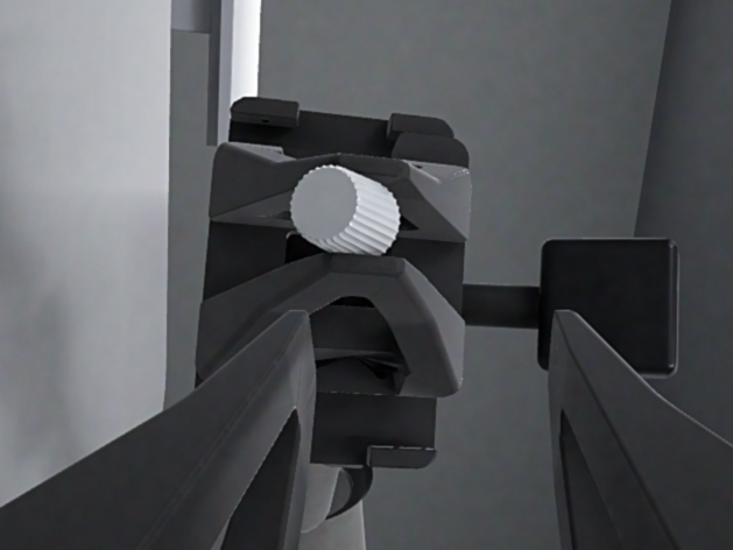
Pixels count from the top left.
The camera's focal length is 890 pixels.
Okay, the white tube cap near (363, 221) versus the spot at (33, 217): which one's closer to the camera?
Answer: white tube cap near (363, 221)
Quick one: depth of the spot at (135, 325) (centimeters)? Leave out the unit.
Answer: 75
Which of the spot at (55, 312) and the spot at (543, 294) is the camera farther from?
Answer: spot at (55, 312)
